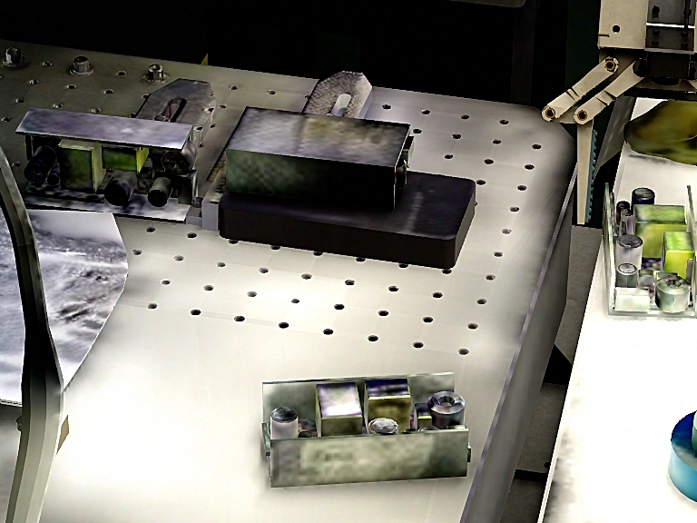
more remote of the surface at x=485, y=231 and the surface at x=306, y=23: the surface at x=306, y=23
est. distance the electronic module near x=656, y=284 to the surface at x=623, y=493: 0.17 metres
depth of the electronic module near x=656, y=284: 1.39 metres
